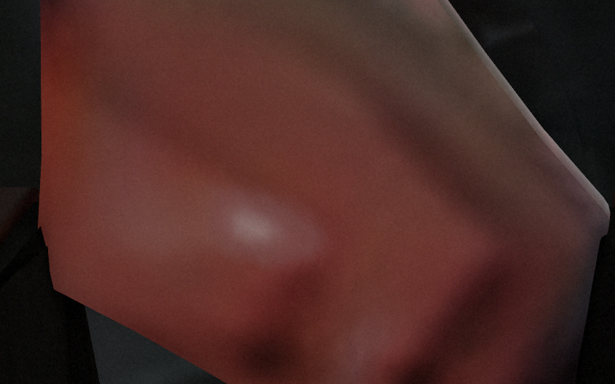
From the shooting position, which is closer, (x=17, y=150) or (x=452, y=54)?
(x=452, y=54)

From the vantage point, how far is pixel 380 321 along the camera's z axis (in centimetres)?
6.0

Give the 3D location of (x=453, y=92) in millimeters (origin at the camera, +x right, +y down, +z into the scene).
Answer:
(9, -6, 52)

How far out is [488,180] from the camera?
0.055m

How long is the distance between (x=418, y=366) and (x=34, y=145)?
0.076 meters

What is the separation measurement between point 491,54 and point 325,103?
0.075 meters

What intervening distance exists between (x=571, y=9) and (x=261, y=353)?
0.243 ft

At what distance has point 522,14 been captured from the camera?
0.393 ft

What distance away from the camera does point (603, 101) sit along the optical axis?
117mm

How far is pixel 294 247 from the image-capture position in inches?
2.26

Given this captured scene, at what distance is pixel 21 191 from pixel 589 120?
0.083 metres

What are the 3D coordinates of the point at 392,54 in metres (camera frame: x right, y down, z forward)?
(0.005, -0.008, 0.051)

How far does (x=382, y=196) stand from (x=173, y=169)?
0.043ft

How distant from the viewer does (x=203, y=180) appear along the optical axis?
5.5 cm

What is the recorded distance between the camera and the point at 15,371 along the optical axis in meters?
0.050

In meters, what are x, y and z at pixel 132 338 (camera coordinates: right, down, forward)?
(-0.024, 0.020, 0.125)

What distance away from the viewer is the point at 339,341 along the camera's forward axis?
6.0cm

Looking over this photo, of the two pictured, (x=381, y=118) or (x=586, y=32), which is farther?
(x=586, y=32)

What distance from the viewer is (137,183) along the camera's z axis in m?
0.055

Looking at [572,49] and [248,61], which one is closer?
[248,61]
